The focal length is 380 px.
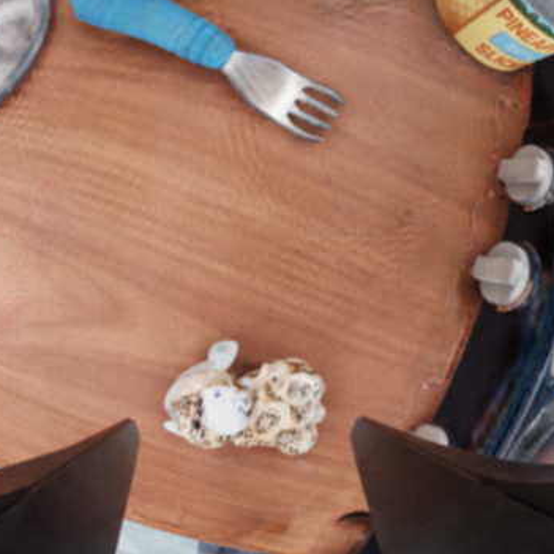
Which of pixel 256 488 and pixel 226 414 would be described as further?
pixel 256 488

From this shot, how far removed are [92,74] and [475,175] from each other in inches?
7.14

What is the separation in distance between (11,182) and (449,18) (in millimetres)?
220

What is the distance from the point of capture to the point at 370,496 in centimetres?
10.0

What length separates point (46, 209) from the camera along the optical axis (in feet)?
0.461

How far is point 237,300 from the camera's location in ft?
0.516

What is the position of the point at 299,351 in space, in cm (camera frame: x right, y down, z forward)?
(1.0, 3.3, 16.4)

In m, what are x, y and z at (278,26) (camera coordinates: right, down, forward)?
(0.004, -0.110, 0.140)

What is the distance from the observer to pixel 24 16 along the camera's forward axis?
0.121m

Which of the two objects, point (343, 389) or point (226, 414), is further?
point (343, 389)

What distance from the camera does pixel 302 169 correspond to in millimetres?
152

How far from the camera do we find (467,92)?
15.4 centimetres

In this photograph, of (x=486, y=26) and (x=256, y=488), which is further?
(x=256, y=488)

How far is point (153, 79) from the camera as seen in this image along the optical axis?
0.452 feet

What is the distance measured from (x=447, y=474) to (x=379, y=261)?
10.8 centimetres

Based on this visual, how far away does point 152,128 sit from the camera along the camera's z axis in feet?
0.464
